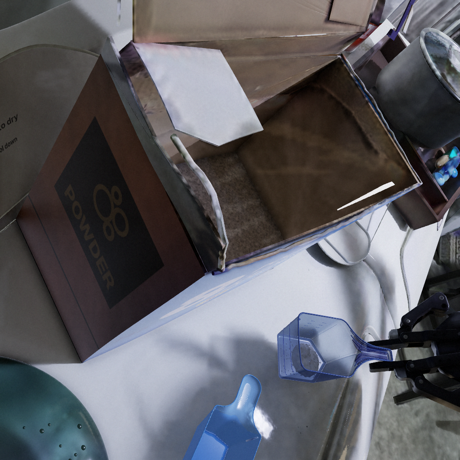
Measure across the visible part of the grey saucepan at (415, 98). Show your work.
Actual size ≈ 18.4 cm
Edge pixels: (393, 58), (443, 146)
Apparent size = √((443 − 393)² + (146 − 58)²) = 101 px
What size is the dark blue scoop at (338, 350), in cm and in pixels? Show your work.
Actual size ≈ 13.5 cm
Edge pixels: (277, 343), (393, 358)
Apparent size = √((393 − 277)² + (358 − 343)²) = 117 px
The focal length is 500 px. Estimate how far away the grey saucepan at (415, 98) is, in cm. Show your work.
Distance from the camera = focal length × actual size ÷ apparent size = 500 × 18.4 ÷ 101 = 91.1 cm
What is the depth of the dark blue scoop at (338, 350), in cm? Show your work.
Distance from the camera = focal length × actual size ÷ apparent size = 500 × 13.5 ÷ 117 = 57.7 cm
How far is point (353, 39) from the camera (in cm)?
48.7
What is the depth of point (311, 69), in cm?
51.2
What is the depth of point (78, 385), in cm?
47.5
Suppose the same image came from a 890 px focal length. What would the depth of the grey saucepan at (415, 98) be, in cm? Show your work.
Distance from the camera = focal length × actual size ÷ apparent size = 890 × 18.4 ÷ 101 = 162.1 cm
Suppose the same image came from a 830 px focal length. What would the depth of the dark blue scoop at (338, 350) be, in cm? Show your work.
Distance from the camera = focal length × actual size ÷ apparent size = 830 × 13.5 ÷ 117 = 95.8 cm
